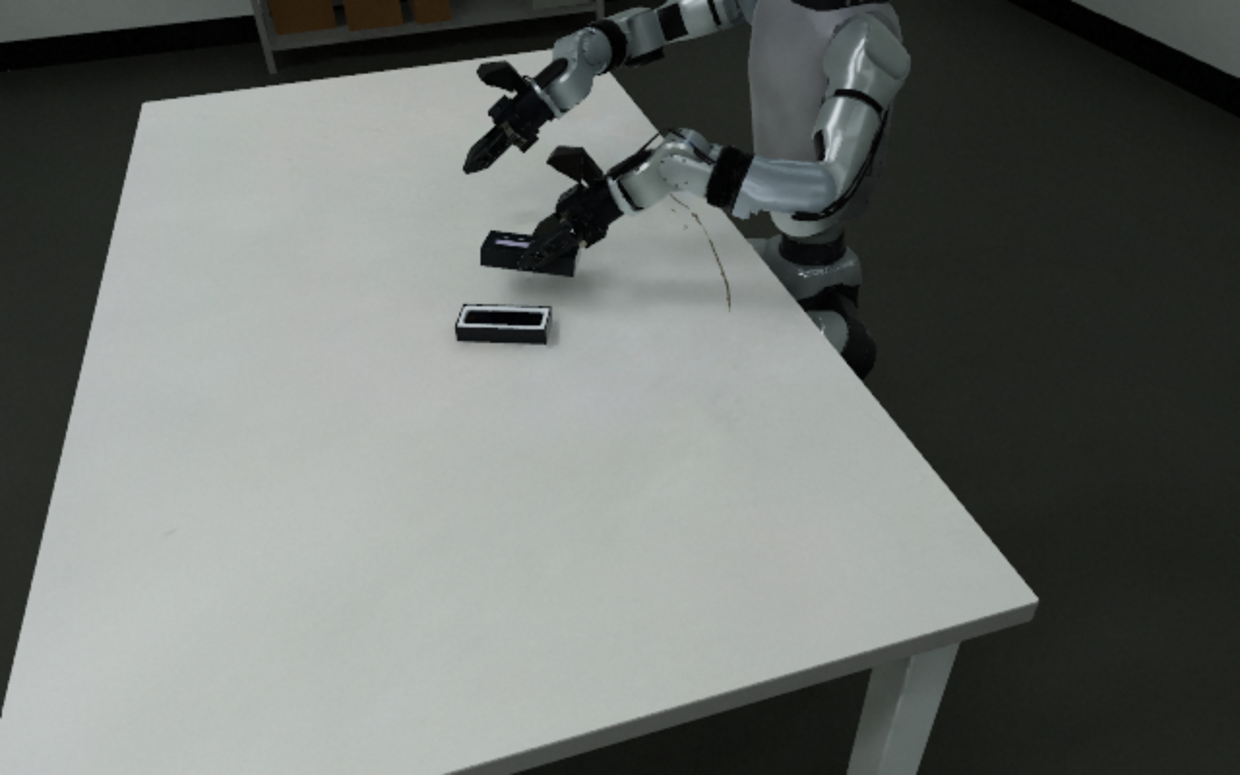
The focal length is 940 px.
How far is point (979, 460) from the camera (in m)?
2.02
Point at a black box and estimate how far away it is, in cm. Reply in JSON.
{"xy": [481, 332], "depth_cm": 105.9}
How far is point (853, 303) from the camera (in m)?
1.34
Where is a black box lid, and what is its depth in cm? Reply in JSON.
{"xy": [500, 247], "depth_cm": 109.7}
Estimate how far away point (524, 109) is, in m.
1.19
